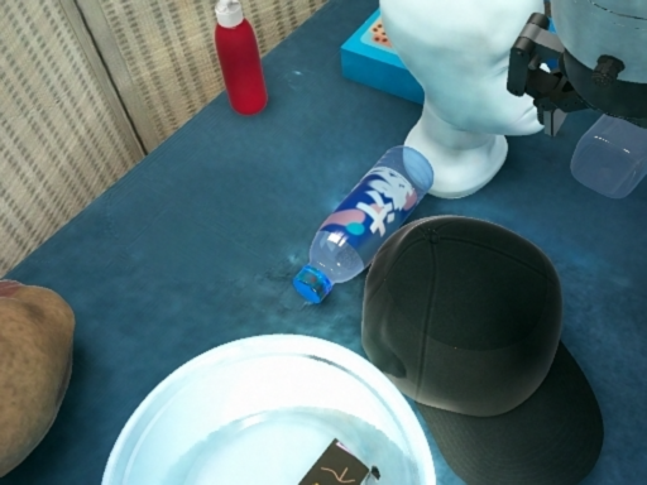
I'm wondering how far the red bottle at (240,52) is from the black cap at (465,361). Measure in cm.
=> 48.9 centimeters
I'm wondering how far the spot at pixel (157,52) is from the spot at pixel (556,161). Measure in cm.
=> 67.1 centimeters
I'm wondering how far the spot at pixel (416,306) is from the spot at pixel (507,43). Measure in cm.
=> 26.4 centimeters
I'm wondering how far the spot at pixel (200,253) is from the spot at pixel (624,3). Measure in cm.
=> 58.8 centimeters
